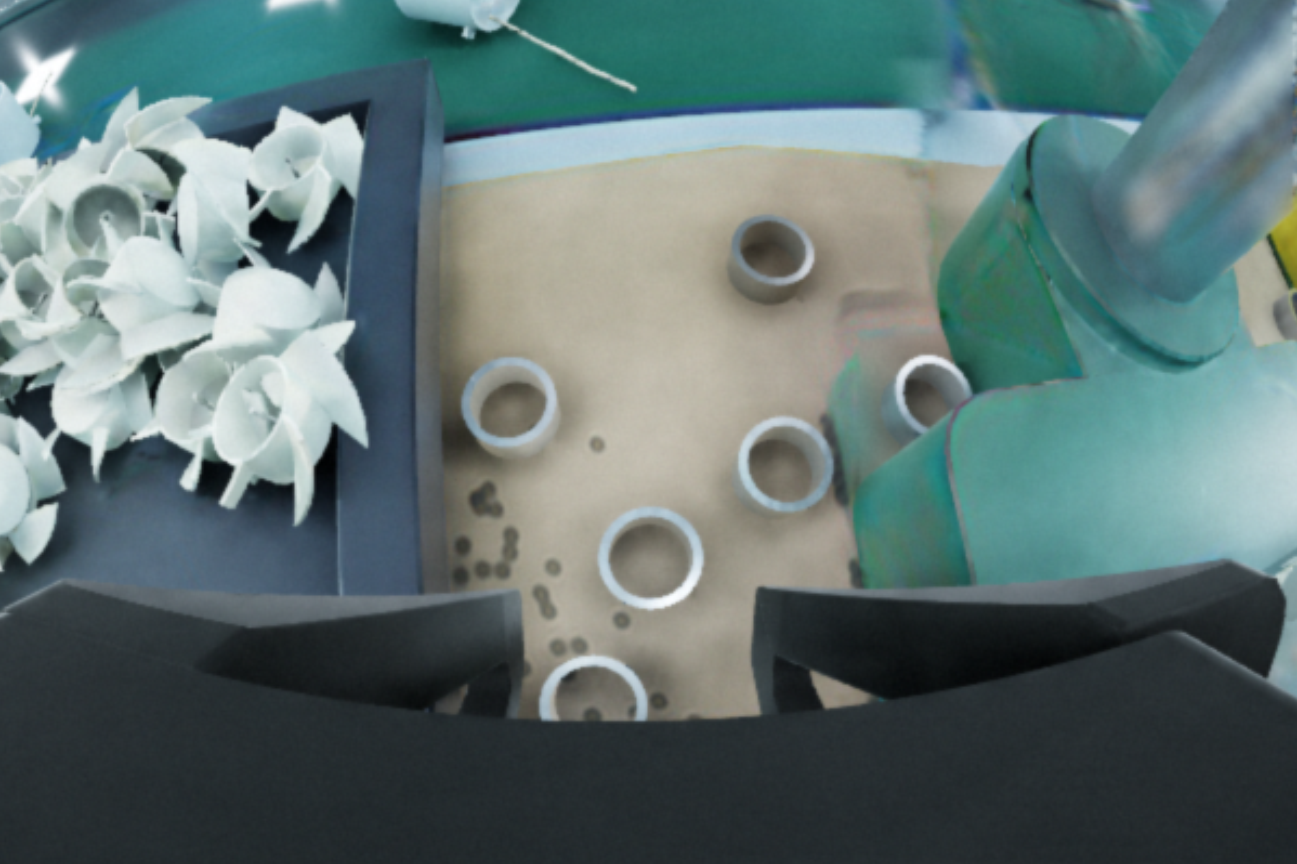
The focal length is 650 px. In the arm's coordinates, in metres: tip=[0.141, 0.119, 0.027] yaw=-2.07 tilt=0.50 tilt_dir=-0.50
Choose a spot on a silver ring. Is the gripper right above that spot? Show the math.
Silver ring: at (613, 531)
Where the gripper would land: (630, 633)
Gap right in the image: about -0.004 m
Gap up in the image: about 0.023 m
Image right, in the arm's axes = (cos(yaw), sin(yaw)) = (cos(-2.07), sin(-2.07)) = (-0.479, -0.878)
Image up, in the arm's axes = (-sin(yaw), cos(yaw)) = (0.878, -0.479)
Move = gap right * image right + gap up * image up = -0.004 * (-0.479, -0.878) + 0.023 * (0.878, -0.479) = (0.022, -0.008) m
New position = tip + move = (0.141, 0.119) + (0.022, -0.008) = (0.163, 0.111) m
Length of the move = sqrt(0.022^2 + (-0.008)^2) = 0.023 m
Lined up (within 0.02 m)? 0.023 >= 0.02, so no
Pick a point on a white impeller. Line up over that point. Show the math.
White impeller: at (100, 265)
Where the gripper would land: (630, 633)
Gap right in the image: about -0.145 m
Gap up in the image: about 0.077 m
Image right, in the arm's axes = (cos(yaw), sin(yaw)) = (cos(-2.07), sin(-2.07)) = (-0.479, -0.878)
Image up, in the arm's axes = (-sin(yaw), cos(yaw)) = (0.878, -0.479)
Move = gap right * image right + gap up * image up = -0.145 * (-0.479, -0.878) + 0.077 * (0.878, -0.479) = (0.137, 0.090) m
New position = tip + move = (0.141, 0.119) + (0.137, 0.090) = (0.278, 0.209) m
Length of the move = sqrt(0.137^2 + 0.090^2) = 0.164 m
Already lined up (within 0.02 m)? 0.164 >= 0.02, so no
